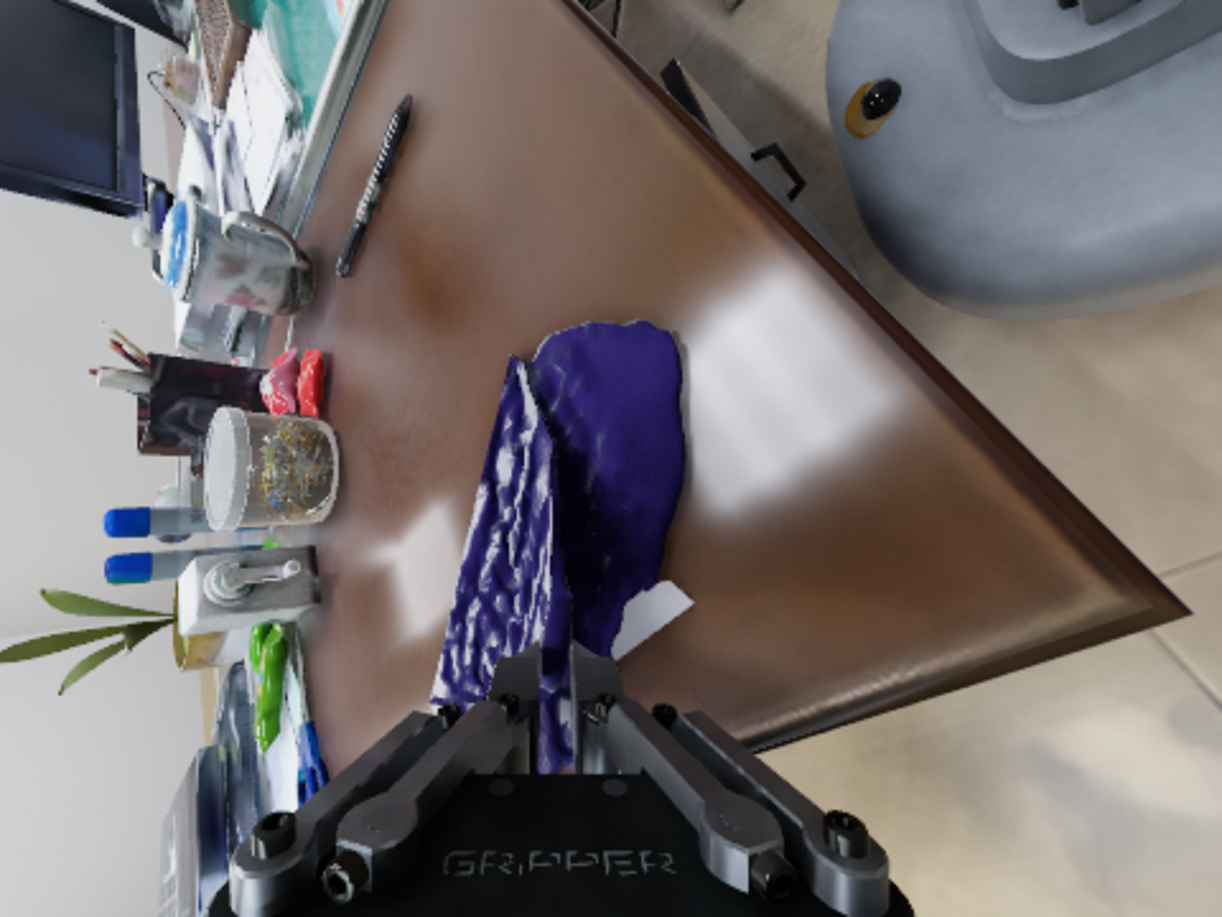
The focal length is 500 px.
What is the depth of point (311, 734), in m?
0.427
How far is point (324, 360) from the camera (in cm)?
45.5
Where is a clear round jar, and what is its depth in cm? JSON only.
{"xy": [311, 469], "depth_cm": 40.1}
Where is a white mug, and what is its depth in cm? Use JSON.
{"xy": [278, 276], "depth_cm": 44.7}
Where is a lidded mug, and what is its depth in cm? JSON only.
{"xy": [176, 225], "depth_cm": 39.9}
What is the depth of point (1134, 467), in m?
0.607
